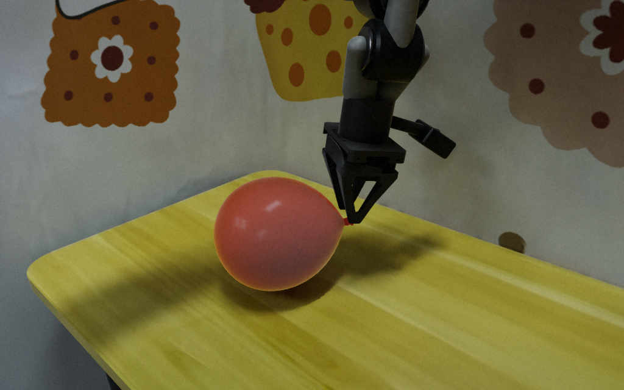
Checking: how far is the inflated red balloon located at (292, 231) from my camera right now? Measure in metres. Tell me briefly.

0.497 m.

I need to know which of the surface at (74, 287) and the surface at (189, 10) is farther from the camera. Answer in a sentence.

The surface at (189, 10) is more distant.

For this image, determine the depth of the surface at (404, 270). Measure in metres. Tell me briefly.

0.592 m.

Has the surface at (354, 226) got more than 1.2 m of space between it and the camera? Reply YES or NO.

NO.

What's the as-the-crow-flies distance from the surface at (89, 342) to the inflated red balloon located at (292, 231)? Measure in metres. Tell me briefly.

Just about 0.242 m.

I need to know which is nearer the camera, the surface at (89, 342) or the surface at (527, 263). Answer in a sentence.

The nearer one is the surface at (89, 342).

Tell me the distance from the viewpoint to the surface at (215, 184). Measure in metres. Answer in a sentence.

That's 0.848 m.

